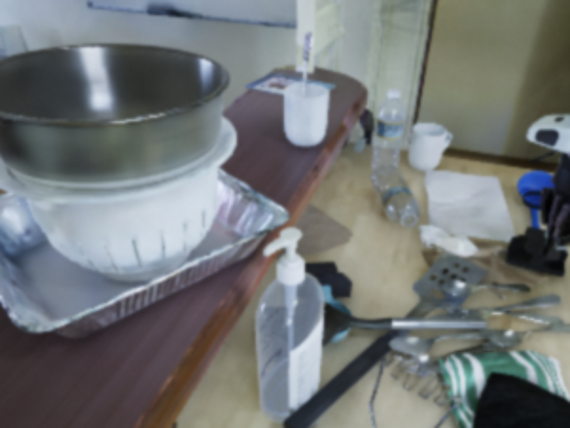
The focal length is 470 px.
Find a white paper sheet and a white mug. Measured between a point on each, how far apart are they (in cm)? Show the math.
White paper sheet: at (453, 207), depth: about 103.6 cm
White mug: at (298, 108), depth: about 84.5 cm
Gap across the image: about 37.4 cm
Depth gap = 103.6 - 84.5 = 19.1 cm
Total distance = sqrt(gap across the image^2 + depth gap^2) = sqrt(37.4^2 + 19.1^2) = 42.0 cm
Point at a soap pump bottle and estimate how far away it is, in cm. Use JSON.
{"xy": [275, 334], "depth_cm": 50.1}
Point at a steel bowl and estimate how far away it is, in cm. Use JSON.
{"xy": [76, 107], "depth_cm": 59.2}
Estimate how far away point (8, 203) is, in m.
0.607
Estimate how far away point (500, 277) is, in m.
0.844
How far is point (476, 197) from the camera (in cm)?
107.2
